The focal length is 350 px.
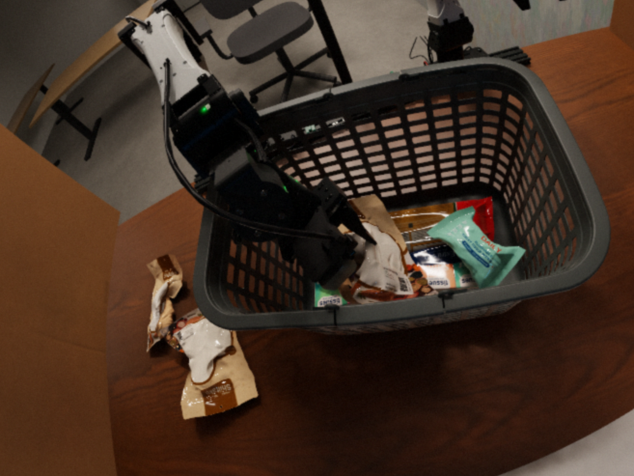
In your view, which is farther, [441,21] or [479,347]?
[441,21]

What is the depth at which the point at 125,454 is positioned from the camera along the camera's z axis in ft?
2.061

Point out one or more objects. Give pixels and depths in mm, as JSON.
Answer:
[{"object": "grey plastic basket", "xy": [428, 86], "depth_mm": 406}]

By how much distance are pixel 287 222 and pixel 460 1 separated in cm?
195.3

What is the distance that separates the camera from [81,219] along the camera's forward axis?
82.7cm

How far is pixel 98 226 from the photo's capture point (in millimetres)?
887

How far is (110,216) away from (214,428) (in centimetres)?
70.3

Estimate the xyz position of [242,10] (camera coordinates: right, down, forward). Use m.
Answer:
(-0.450, -1.338, 1.741)

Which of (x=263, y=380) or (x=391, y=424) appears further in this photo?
(x=263, y=380)

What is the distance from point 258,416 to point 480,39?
1.993 meters

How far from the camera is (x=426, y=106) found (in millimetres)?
433

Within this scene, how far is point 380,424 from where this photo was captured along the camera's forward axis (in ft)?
1.618

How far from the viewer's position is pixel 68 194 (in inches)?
31.42

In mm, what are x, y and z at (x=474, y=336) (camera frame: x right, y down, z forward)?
(246, 155, 498)

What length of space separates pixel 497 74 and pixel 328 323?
0.361 m

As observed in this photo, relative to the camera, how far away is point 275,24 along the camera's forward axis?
1678 mm

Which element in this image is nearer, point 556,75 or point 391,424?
point 391,424

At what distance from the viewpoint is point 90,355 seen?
0.718m
